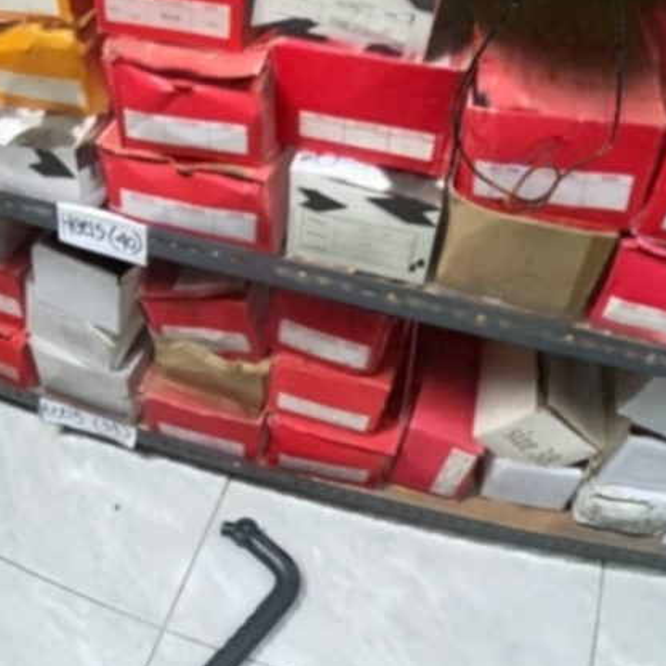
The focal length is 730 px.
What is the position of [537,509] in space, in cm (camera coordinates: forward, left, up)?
(103.8, -30.5, -26.6)

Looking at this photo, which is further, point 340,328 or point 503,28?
point 340,328

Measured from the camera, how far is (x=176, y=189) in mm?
686

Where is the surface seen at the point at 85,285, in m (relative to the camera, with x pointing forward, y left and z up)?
(0.851, 0.302, 0.055)

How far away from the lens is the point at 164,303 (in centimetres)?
85.0

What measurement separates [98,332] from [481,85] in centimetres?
60.4

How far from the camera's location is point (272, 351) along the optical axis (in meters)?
0.920

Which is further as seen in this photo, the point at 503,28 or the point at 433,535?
the point at 433,535

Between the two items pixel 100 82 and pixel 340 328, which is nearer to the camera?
pixel 100 82

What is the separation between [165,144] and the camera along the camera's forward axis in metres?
0.653

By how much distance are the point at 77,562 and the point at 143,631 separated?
0.471 ft

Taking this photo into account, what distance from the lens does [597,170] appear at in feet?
1.958

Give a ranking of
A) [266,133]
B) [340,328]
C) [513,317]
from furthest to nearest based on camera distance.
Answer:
[340,328] > [513,317] > [266,133]

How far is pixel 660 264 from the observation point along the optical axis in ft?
2.133

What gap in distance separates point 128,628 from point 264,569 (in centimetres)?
21.4

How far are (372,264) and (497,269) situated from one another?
12.6cm

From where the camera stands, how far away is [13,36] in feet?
2.029

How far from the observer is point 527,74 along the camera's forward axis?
0.606 meters

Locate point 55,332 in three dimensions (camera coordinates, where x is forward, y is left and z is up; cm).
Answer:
(97.9, 39.3, -0.4)

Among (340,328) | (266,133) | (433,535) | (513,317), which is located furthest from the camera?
(433,535)

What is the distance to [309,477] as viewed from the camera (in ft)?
3.422

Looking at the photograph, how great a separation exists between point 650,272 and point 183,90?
0.471 metres

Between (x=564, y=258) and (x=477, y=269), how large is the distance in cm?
8.8
